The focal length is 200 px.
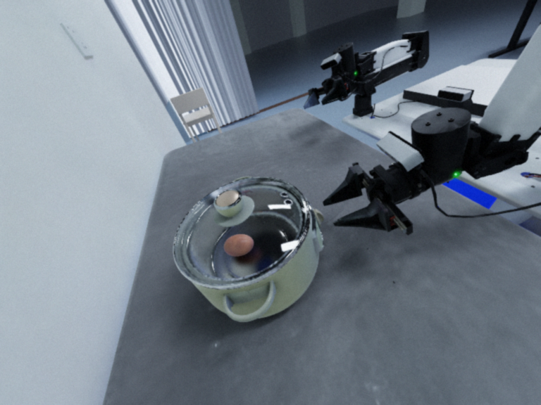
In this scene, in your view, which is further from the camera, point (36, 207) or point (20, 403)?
point (36, 207)

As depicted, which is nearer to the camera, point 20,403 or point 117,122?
point 20,403

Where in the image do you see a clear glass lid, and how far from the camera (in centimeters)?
(229, 219), 30.7 centimeters

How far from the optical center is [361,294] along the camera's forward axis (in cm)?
33.6

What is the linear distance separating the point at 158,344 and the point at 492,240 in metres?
0.627

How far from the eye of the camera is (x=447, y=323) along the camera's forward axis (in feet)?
0.930

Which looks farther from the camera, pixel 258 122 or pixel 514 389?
pixel 258 122

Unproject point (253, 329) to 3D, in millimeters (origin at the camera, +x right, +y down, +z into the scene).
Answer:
(-29, 219, 339)

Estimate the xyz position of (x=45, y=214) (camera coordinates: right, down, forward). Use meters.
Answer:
(-0.398, 0.021, 0.348)

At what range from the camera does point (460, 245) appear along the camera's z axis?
35.6 centimetres

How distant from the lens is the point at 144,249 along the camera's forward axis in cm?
55.1

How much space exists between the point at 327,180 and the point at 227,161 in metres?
0.430

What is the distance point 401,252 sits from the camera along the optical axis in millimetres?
371

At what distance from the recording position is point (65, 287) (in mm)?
332

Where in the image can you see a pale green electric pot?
(270, 299)

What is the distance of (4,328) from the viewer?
0.810ft

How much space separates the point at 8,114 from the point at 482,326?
0.838 meters

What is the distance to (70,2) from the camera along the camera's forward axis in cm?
72.7

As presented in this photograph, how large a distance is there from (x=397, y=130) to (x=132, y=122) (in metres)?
1.024
